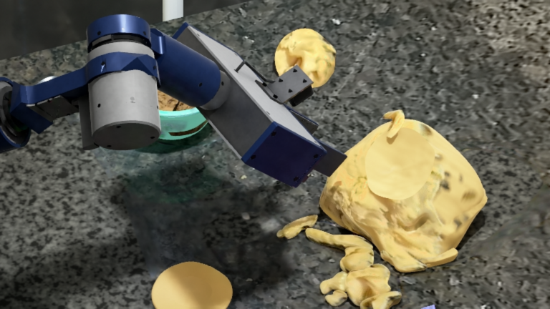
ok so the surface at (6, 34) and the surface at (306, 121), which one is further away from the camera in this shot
The surface at (6, 34)

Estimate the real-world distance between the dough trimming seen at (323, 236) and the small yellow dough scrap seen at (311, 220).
0.1 feet

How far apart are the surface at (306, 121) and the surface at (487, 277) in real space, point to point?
0.7 feet

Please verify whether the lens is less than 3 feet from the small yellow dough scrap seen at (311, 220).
No

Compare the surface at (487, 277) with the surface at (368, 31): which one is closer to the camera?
The surface at (487, 277)

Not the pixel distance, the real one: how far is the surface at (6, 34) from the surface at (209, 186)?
4.4 feet

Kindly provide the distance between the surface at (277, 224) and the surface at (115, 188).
0.5 feet

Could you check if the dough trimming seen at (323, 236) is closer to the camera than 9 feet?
Yes

